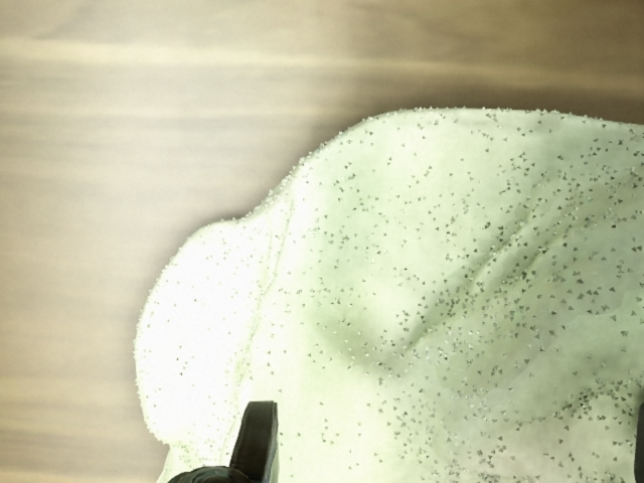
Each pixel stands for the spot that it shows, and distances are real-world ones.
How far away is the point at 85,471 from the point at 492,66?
224mm

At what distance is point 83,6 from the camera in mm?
234

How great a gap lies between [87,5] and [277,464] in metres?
0.18

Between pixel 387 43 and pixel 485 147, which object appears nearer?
pixel 485 147

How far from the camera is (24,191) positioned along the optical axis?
24.6 cm

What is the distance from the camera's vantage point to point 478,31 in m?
0.23

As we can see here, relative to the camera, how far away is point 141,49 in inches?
9.31

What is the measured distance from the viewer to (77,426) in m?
0.26

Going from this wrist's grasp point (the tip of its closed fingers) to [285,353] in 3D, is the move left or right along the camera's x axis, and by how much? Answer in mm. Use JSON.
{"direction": "left", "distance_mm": 43}

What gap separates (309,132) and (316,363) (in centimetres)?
8.9

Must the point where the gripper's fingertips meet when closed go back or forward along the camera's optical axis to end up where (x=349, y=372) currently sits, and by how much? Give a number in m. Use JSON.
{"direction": "forward", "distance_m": 0.031}

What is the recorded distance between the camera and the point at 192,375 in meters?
0.24

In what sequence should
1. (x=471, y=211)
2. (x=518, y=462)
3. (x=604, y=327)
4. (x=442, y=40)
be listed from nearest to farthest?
(x=604, y=327) → (x=518, y=462) → (x=471, y=211) → (x=442, y=40)

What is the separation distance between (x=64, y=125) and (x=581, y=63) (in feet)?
0.62

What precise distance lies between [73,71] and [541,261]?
0.17 m

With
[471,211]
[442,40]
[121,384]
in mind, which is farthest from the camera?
[121,384]

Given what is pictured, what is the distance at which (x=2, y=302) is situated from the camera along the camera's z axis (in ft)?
0.83

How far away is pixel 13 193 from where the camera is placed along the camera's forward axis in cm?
24.6

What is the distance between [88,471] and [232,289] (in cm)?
10.4

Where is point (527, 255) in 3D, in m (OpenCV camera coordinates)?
(0.058, 0.004, 0.186)

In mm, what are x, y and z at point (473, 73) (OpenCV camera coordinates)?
(55, -60, 237)

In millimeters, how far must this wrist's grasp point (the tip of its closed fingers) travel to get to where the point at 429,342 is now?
28

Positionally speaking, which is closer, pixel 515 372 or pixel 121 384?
pixel 515 372

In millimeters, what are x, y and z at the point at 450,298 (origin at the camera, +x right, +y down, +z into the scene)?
(40, 18, 203)

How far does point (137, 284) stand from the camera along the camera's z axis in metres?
0.25

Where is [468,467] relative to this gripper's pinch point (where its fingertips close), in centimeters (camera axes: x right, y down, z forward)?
(0.7, 1.6, 0.7)
